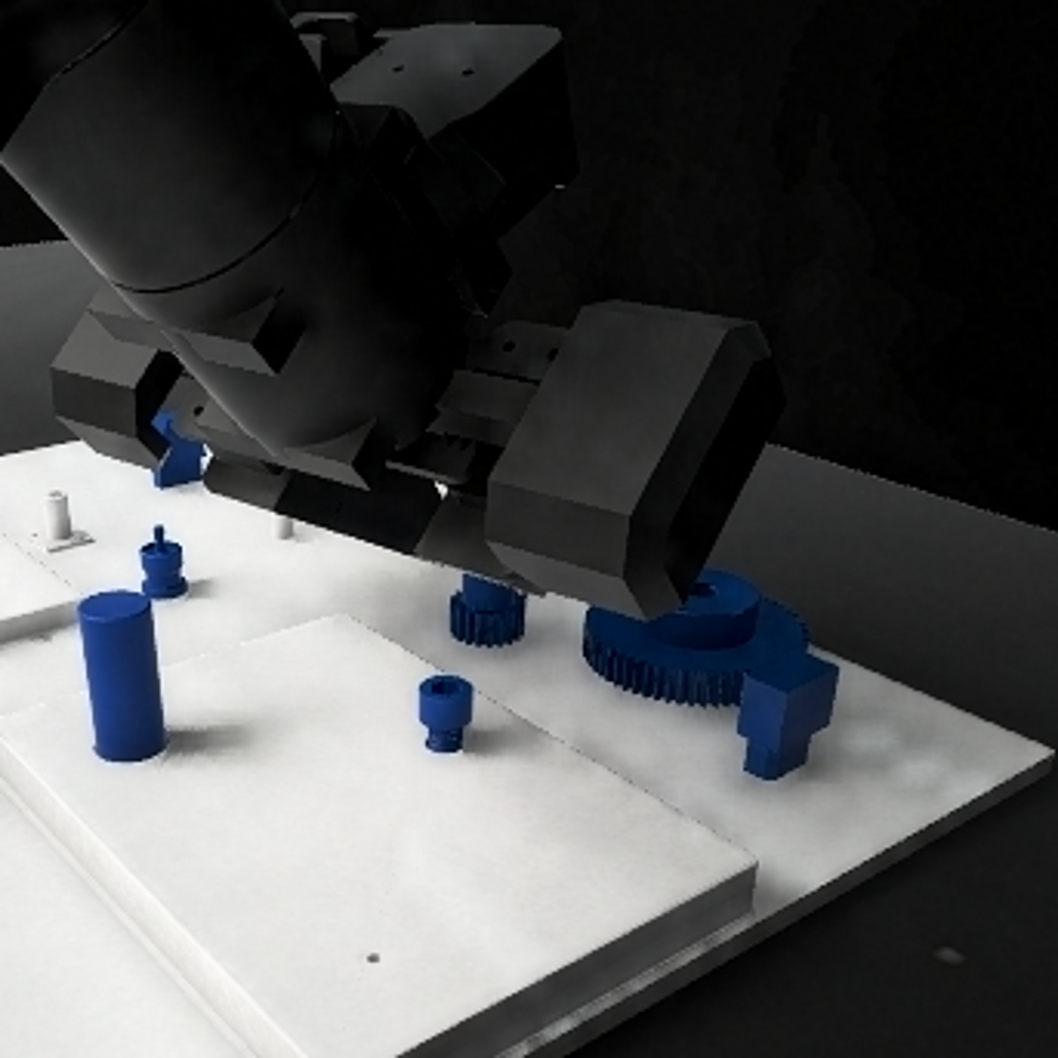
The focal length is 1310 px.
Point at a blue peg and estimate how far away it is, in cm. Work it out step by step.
Pixel: (112, 624)
Edges: (112, 589), (131, 761)
Size in pixels = √((131 - 112)² + (761 - 589)²) = 173 px
True size ≈ 3.9 cm
Distance from the camera = focal length × true size / size in pixels = 1310 × 3.9 / 173 = 29.5 cm
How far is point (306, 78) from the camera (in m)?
0.23
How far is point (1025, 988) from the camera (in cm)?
26.0
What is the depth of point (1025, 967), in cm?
26.6
